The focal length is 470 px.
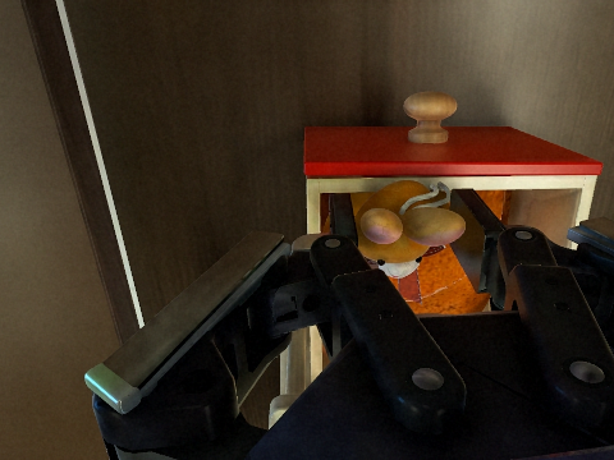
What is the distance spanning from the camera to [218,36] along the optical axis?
24.0 centimetres

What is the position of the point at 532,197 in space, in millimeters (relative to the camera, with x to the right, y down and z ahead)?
(108, -16, 219)

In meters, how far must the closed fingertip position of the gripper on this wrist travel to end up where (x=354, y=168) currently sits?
0.024

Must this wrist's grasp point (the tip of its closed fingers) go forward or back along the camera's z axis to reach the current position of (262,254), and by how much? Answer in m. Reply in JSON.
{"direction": "back", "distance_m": 0.058}

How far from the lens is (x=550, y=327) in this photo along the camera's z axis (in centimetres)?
8.2

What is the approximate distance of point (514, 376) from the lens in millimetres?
80

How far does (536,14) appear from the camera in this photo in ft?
0.766

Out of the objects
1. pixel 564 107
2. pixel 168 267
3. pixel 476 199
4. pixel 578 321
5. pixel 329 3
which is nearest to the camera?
pixel 578 321

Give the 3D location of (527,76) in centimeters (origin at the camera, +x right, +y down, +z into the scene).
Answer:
(11.9, -8.3, 24.7)

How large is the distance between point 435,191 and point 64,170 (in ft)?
0.393

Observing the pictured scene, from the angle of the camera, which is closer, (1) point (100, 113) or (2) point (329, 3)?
(2) point (329, 3)

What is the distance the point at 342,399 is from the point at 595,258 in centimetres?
7.7

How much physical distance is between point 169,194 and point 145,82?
64mm

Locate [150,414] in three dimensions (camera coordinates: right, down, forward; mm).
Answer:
(-25, 30, 76)

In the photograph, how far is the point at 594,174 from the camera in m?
0.176

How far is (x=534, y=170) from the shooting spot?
17.6cm

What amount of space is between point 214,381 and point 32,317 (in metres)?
0.107

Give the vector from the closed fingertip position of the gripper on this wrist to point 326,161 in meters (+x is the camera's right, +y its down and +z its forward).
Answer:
(-0.026, -0.020, 0.005)

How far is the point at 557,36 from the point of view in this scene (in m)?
0.238

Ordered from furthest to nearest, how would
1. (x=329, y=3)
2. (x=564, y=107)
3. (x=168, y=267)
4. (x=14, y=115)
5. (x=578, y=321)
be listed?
(x=168, y=267) > (x=564, y=107) > (x=329, y=3) > (x=14, y=115) > (x=578, y=321)

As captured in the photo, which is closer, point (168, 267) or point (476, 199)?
point (476, 199)

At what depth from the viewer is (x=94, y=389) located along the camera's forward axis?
78mm

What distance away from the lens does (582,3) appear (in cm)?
23.1

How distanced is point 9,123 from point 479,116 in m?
0.220

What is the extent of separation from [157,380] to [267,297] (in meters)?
0.042

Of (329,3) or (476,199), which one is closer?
(476,199)

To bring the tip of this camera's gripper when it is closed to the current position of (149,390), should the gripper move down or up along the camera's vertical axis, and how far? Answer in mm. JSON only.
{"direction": "down", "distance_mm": 33}
